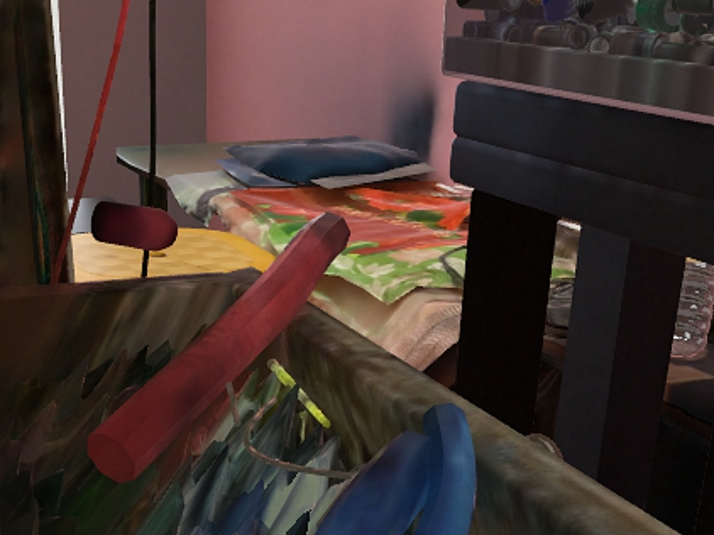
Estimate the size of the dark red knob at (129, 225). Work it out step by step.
Actual span ~ 2.6 cm
Edges: (91, 219), (177, 233)
Apparent span = sqrt((177 - 91)**2 + (233 - 219)**2) = 87 px
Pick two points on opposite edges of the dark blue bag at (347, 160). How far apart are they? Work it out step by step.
Actual span ~ 32.5 cm
Edges: (228, 172), (417, 154)
Apparent span = sqrt((417 - 228)**2 + (172 - 154)**2) = 190 px
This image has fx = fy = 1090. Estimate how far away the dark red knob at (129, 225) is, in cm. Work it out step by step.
Depth = focal length * actual span / apparent span = 1090 * 2.6 / 87 = 32.6 cm
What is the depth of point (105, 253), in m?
1.282
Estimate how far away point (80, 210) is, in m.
2.010
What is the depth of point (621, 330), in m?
0.809
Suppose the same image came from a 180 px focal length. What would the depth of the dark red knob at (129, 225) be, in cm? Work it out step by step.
Depth = focal length * actual span / apparent span = 180 * 2.6 / 87 = 5.4 cm
